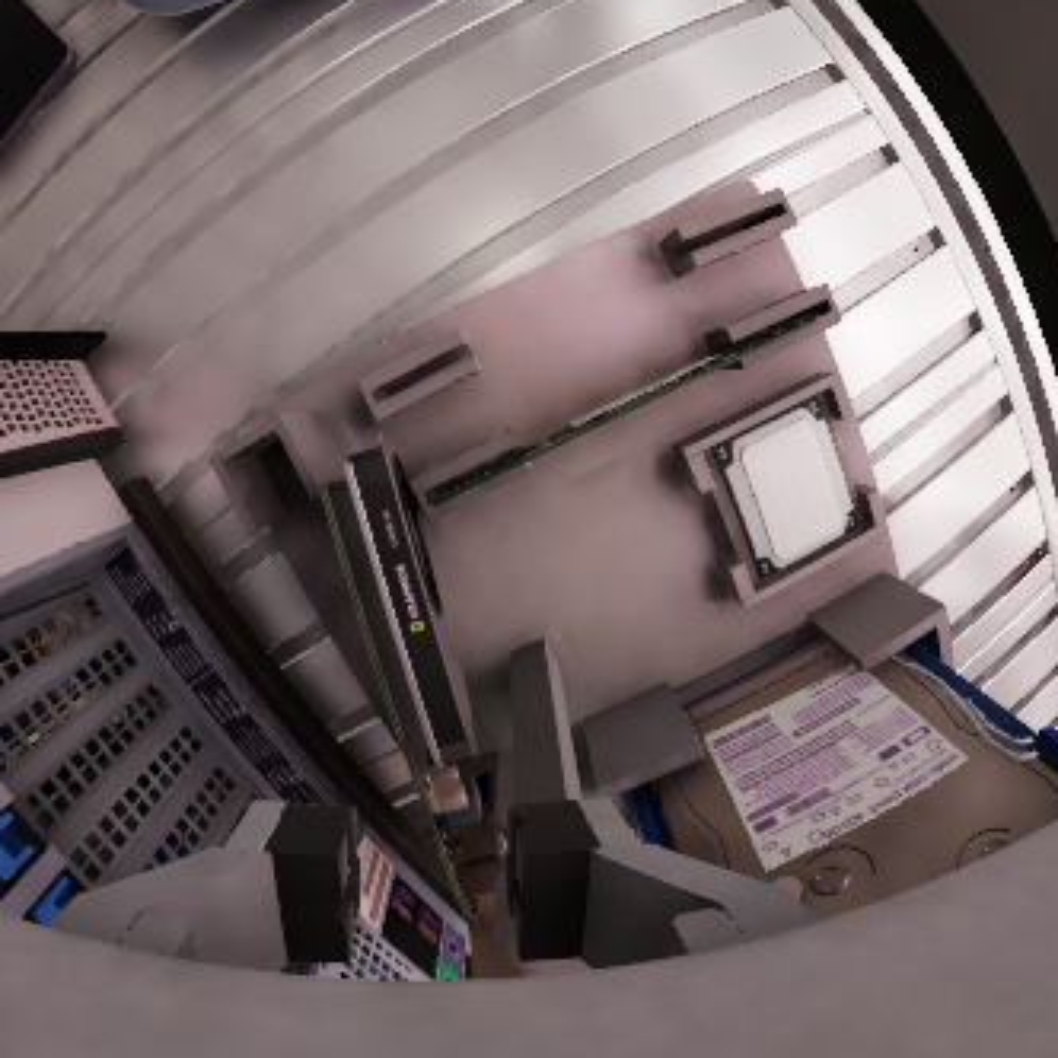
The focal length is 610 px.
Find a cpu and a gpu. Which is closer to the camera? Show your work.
Cpu: at (788, 524), depth ≈ 19.2 cm
Gpu: at (387, 511), depth ≈ 14.7 cm
Comparison: 14.7 < 19.2
Closer to the camera: gpu
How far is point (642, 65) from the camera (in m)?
0.18
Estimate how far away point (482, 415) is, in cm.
20.5
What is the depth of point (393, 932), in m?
0.20
